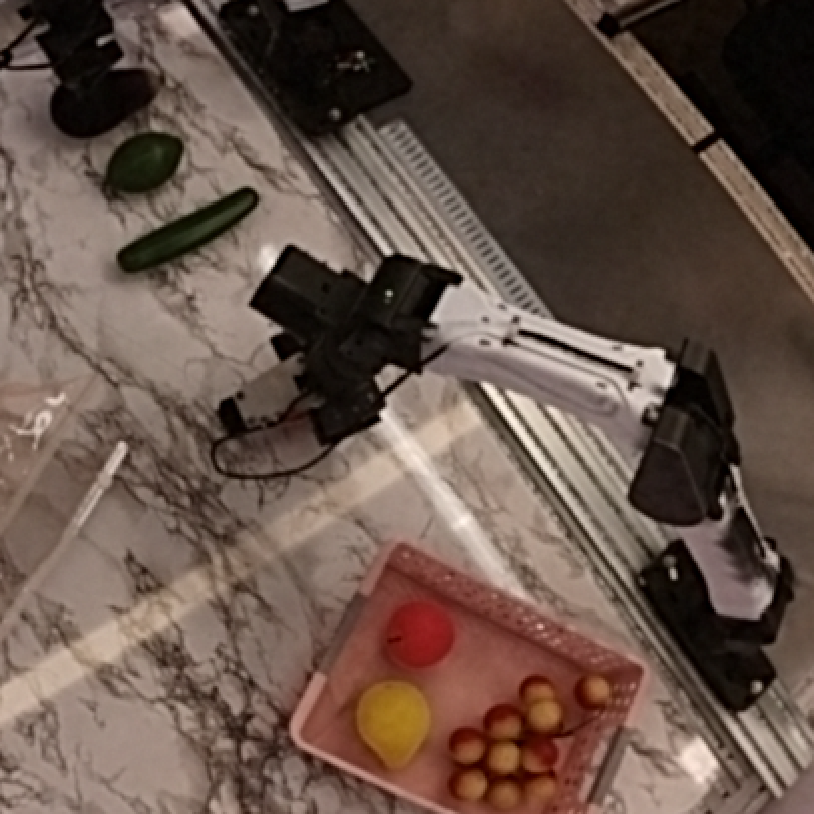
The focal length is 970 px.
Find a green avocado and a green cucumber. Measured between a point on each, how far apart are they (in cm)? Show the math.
Green avocado: at (139, 175), depth ~ 98.5 cm
Green cucumber: at (143, 253), depth ~ 96.4 cm
Offset in the image plane ~ 8.3 cm
Depth offset = 98.5 - 96.4 = 2.1 cm
Distance = sqrt(offset in the image plane**2 + depth offset**2) = sqrt(8.3**2 + 2.1**2) = 8.6 cm
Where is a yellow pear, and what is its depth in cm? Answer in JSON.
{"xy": [381, 722], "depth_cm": 79.5}
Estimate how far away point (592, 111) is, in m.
1.233
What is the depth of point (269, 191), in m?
1.068
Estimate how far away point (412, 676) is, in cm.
87.2
